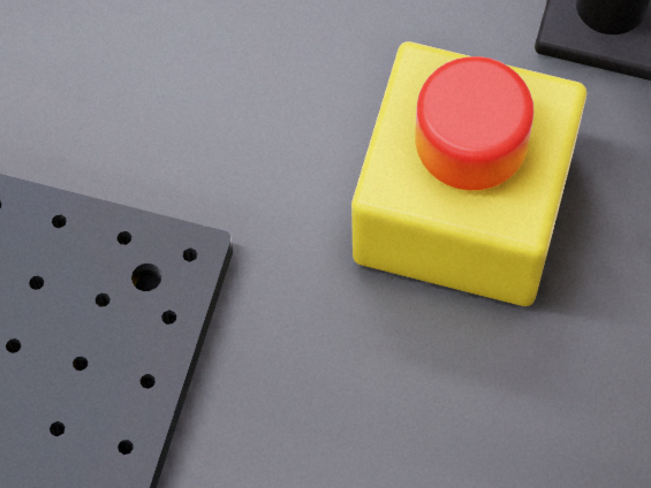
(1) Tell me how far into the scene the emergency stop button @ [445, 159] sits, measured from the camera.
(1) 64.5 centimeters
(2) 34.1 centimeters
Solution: (1) 64.5 centimeters
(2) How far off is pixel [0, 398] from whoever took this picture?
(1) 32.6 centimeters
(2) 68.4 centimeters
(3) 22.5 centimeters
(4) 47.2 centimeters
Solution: (2) 68.4 centimeters
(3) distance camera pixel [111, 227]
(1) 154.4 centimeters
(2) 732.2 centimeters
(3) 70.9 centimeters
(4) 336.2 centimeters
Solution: (3) 70.9 centimeters
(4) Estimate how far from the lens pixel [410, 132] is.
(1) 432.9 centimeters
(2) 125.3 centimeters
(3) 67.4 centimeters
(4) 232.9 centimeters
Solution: (3) 67.4 centimeters
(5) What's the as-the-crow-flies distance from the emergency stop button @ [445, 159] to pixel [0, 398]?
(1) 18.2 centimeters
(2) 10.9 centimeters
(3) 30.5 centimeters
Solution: (1) 18.2 centimeters
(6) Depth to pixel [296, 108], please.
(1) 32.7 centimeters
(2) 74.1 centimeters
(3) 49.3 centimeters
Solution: (2) 74.1 centimeters
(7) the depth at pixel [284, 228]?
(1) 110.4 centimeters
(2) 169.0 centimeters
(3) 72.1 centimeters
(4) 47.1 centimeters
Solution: (3) 72.1 centimeters
